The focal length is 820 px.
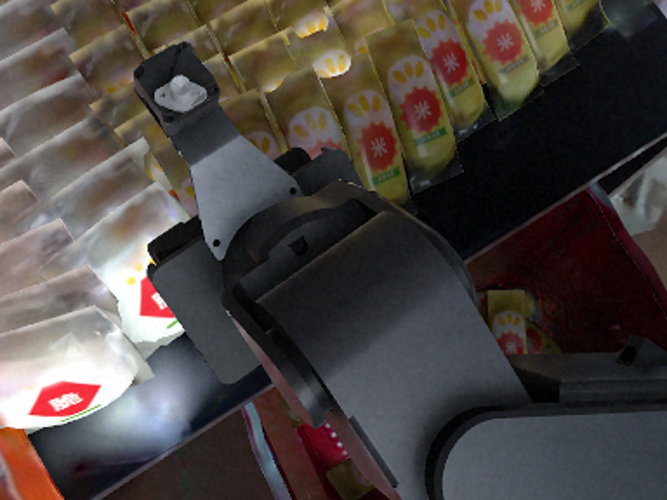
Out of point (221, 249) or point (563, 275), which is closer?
point (221, 249)

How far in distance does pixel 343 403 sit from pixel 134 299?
0.26 m

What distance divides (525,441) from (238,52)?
0.33 metres

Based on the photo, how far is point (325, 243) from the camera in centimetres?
31.6

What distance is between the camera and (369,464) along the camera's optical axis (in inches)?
11.38

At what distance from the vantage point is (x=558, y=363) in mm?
326

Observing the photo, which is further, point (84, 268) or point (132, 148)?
point (132, 148)

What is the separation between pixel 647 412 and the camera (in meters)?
0.29

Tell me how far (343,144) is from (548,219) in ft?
1.02

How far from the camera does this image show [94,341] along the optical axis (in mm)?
470

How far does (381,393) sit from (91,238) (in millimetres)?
268

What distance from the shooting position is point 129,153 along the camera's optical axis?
49.4 cm

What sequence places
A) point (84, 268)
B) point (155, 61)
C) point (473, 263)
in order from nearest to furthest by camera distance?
point (155, 61)
point (84, 268)
point (473, 263)

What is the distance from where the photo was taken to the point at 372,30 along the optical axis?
21.39 inches

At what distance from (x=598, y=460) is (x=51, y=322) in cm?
30.0

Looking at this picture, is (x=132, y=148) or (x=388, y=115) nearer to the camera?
(x=132, y=148)

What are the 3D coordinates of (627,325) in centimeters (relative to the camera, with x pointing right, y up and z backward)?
(26.8, -6.9, -74.2)

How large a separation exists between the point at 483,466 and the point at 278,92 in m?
0.32

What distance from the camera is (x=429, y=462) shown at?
0.27m

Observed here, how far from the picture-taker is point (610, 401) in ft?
0.95

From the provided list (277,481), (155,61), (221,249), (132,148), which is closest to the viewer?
(155,61)

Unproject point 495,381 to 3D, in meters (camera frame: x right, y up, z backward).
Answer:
(0.056, -0.045, -0.280)

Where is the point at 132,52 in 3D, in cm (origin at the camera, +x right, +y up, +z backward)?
(-12.4, 12.1, -50.7)
